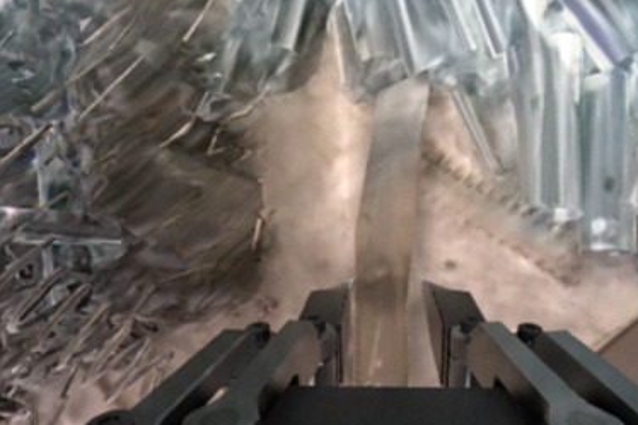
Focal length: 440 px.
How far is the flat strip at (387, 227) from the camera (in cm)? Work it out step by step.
True span ≈ 2.4 cm
Edges: (354, 225), (414, 229)
Span in the image = √((414 - 354)² + (229 - 225)²) = 60 px
Depth = focal length · true span / span in the image = 440 · 2.4 / 60 = 17.6 cm
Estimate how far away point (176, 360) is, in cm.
17.4
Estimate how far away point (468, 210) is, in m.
0.186
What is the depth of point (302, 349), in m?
0.089
